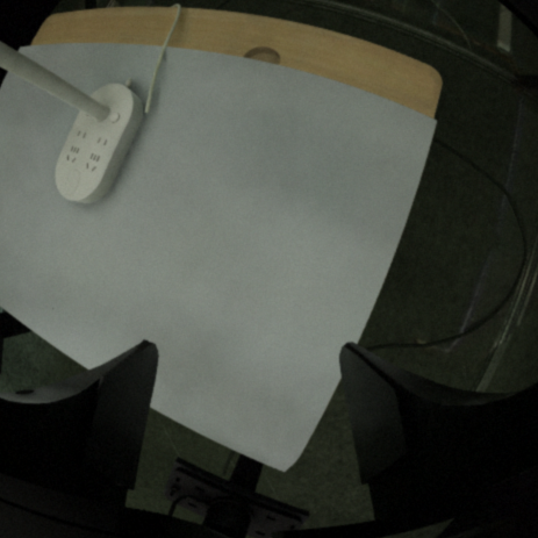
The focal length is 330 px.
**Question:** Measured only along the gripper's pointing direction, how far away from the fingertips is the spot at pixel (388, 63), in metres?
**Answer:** 0.368 m

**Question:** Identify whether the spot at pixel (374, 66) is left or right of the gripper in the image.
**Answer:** right

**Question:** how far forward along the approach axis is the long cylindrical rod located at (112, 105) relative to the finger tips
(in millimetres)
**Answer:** 345 mm

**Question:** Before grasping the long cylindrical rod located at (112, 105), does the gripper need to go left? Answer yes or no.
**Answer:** yes

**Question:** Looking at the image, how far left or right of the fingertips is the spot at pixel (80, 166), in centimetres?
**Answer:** left: 22.8 cm

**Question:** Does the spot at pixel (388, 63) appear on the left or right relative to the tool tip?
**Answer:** right

